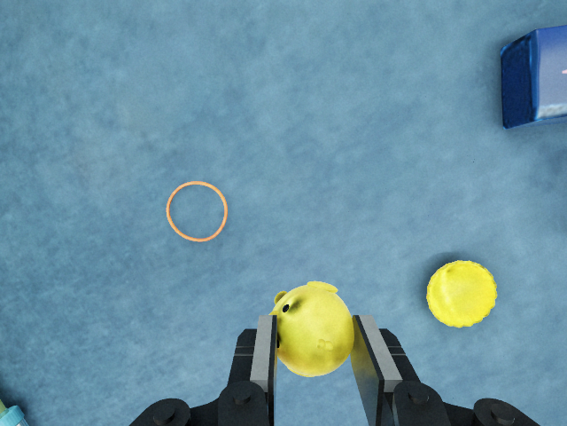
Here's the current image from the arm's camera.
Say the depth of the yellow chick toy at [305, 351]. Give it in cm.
12.2 centimeters
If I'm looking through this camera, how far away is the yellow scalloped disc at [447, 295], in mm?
265 millimeters
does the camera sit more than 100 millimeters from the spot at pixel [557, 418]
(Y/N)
Y
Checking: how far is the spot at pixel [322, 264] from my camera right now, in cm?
26.6 centimeters
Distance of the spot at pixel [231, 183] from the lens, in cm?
25.8 centimeters
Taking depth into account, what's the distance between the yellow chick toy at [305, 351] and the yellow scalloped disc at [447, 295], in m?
0.185 meters
